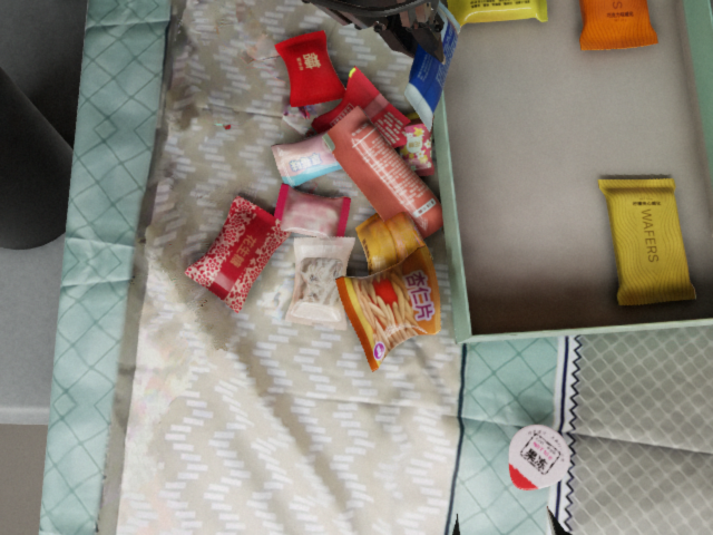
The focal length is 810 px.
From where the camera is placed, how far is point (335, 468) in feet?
2.02

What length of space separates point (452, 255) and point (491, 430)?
0.14m

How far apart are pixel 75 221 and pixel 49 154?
0.409ft

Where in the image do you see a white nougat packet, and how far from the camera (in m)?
(319,264), 0.632 m

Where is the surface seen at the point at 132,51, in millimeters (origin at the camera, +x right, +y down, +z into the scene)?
(-186, -178, 673)

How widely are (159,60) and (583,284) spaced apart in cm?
39.0

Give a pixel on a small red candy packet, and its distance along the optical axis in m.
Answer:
[314, 76], 0.659 m

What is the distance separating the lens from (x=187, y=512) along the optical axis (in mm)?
608

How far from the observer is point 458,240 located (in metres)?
0.60

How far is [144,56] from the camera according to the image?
0.67 meters

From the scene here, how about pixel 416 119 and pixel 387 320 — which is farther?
pixel 416 119

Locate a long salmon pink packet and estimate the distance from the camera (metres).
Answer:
(348, 142), 0.635 metres

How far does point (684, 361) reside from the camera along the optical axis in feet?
2.13

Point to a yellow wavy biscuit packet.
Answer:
[634,225]

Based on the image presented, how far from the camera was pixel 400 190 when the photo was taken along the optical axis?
642mm

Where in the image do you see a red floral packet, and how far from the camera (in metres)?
(259,236), 0.633 metres

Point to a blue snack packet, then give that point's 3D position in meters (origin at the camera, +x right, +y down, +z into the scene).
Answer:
[425, 64], at (0.047, -0.140, 0.561)

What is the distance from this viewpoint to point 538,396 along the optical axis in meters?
0.64

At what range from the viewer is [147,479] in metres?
0.61

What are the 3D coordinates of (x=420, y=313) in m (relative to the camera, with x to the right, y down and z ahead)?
(0.047, 0.034, 0.596)

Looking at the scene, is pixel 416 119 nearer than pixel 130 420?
No

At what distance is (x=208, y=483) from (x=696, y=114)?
0.49 meters
